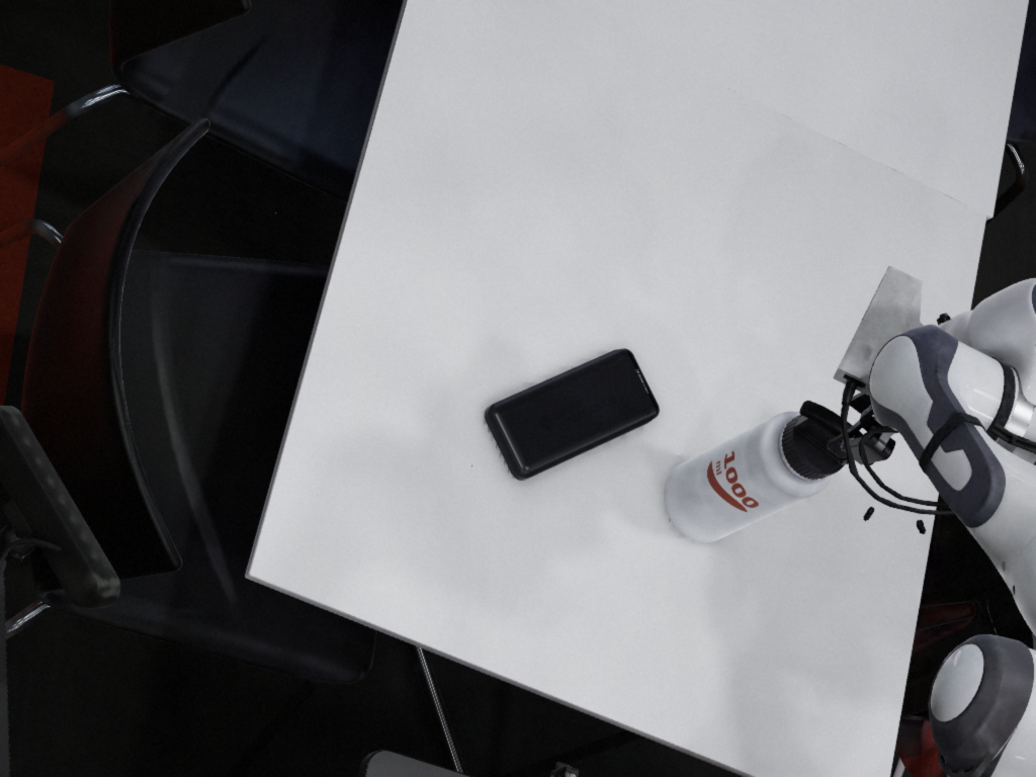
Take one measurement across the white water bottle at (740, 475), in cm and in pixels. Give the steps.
Physical size ≈ 8.9 cm
Opposite edges: (724, 442), (762, 518)
Apparent size = √((762 - 724)² + (518 - 442)²) = 85 px
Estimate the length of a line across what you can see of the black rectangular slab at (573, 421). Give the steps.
Physical size ≈ 8.6 cm
Opposite edges: (553, 377), (587, 452)
Apparent size = √((587 - 553)² + (452 - 377)²) = 82 px
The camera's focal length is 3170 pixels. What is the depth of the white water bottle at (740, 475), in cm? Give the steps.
Distance = focal length × physical size / apparent size = 3170 × 8.9 / 85 = 331.9 cm
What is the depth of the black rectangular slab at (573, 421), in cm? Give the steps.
Distance = focal length × physical size / apparent size = 3170 × 8.6 / 82 = 332.5 cm
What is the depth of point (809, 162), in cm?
361.2
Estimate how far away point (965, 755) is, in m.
2.54
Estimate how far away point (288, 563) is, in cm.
314.7
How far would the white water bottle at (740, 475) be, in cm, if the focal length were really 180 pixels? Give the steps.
Distance = focal length × physical size / apparent size = 180 × 8.9 / 85 = 18.8 cm
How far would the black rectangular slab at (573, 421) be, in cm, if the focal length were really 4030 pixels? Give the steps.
Distance = focal length × physical size / apparent size = 4030 × 8.6 / 82 = 422.7 cm
